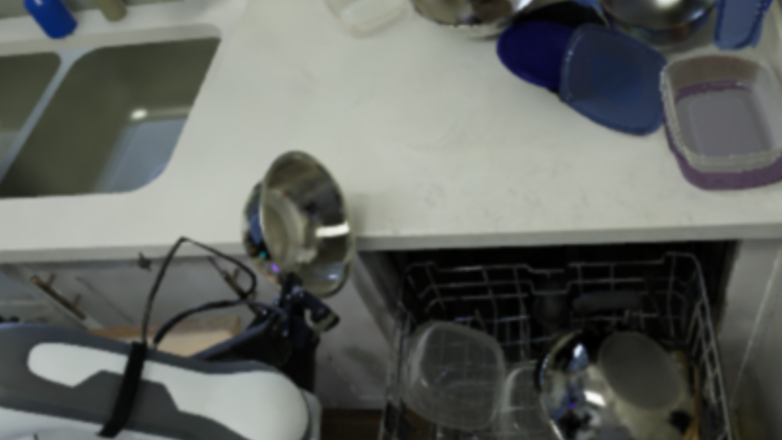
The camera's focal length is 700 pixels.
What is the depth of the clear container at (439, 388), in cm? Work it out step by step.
True size ≈ 18.2 cm
Opposite edges: (402, 358), (504, 392)
Size in the image = √((504 − 402)² + (392 − 358)²) = 108 px
Distance from the camera = focal length × true size ÷ size in the image = 700 × 18.2 ÷ 108 = 118.0 cm
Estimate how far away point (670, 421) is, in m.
1.045
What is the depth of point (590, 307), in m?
1.277
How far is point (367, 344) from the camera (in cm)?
139.9
